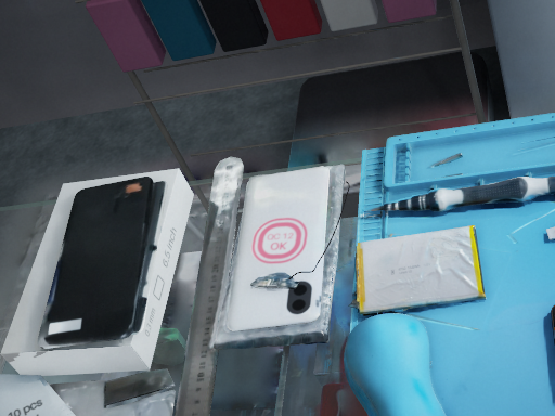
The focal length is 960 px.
The 3D distance between the white phone back shell at <283, 245> and the ruler at <194, 367> comes to 117mm.
The small pointed silvery-blue shard at <272, 282> lies at a distance from the spot at pixel <230, 249> of about 71mm.
The distance between the lens and the ruler at <194, 367> is 711mm.
The clear bag at <296, 334> sits 693mm from the camera.
